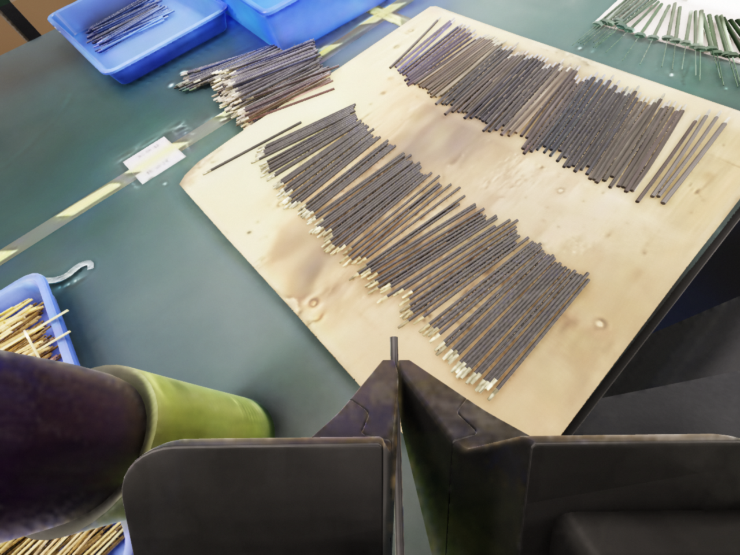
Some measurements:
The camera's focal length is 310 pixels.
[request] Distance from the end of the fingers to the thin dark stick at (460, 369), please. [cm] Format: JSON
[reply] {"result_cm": 14.9}
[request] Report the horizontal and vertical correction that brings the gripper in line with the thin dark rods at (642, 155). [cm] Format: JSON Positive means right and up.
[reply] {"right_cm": 25.9, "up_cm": 10.8}
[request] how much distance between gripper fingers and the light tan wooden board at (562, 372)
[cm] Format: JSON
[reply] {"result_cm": 18.6}
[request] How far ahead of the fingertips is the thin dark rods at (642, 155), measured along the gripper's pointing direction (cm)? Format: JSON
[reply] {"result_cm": 22.2}
